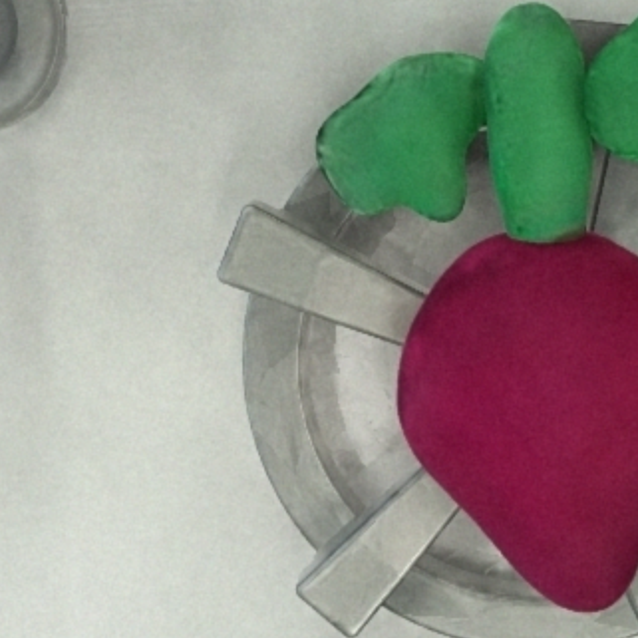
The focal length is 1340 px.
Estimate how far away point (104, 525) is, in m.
0.32
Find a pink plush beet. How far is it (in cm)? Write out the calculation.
Pixel: (611, 360)
Edges: (478, 528), (566, 19)
Apparent size = √((566 − 478)² + (528 − 19)²) = 517 px
True size ≈ 9.7 cm
Depth = focal length × true size ÷ apparent size = 1340 × 9.7 ÷ 517 = 25.1 cm
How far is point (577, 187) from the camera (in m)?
0.25
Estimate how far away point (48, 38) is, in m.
0.29
